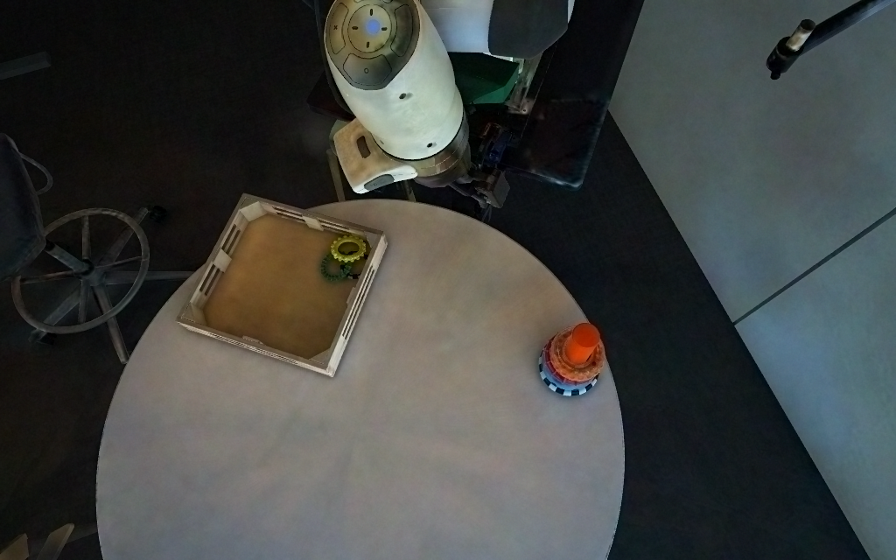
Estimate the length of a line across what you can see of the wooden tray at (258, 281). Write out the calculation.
Physical span ≈ 31.1 cm
Opposite edges: (209, 255), (362, 305)
Span in the image = √((362 − 209)² + (305 − 255)²) = 161 px
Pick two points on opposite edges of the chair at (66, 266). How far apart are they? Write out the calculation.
Physical span ≈ 56.7 cm
Opposite edges: (31, 342), (94, 208)
Span in the image = √((94 − 31)² + (342 − 208)²) = 148 px
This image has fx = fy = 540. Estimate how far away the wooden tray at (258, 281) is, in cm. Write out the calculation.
Depth = focal length × physical span / span in the image = 540 × 31.1 / 161 = 104.3 cm
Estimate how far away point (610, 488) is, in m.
0.886
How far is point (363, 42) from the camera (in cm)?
36.4
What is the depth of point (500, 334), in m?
0.994
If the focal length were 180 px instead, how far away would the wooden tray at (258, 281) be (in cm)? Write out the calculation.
Depth = focal length × physical span / span in the image = 180 × 31.1 / 161 = 34.8 cm
